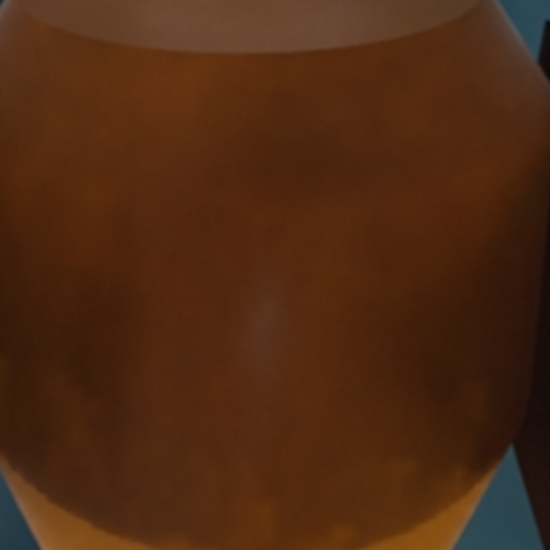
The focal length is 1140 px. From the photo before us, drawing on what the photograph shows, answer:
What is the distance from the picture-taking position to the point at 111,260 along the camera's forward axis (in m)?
0.051

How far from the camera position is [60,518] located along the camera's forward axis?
6.1 centimetres

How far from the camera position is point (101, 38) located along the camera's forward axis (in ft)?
0.170

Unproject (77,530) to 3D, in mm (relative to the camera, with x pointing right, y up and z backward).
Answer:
(-11, -14, -61)

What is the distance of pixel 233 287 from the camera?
5.1 centimetres

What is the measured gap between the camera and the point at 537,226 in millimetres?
59

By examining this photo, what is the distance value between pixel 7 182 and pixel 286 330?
0.048 ft

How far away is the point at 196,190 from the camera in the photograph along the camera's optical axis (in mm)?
49

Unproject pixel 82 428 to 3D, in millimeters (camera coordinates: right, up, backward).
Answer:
(-10, -8, -56)

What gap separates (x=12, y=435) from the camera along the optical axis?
0.060 metres

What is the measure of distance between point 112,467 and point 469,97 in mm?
25

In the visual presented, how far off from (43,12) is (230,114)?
0.48 inches

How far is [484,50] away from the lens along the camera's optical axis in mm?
55

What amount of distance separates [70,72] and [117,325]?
0.012 meters

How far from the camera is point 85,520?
59mm

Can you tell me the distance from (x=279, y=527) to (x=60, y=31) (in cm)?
2.6

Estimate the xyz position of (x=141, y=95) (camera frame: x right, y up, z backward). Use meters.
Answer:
(-0.006, 0.008, -0.050)
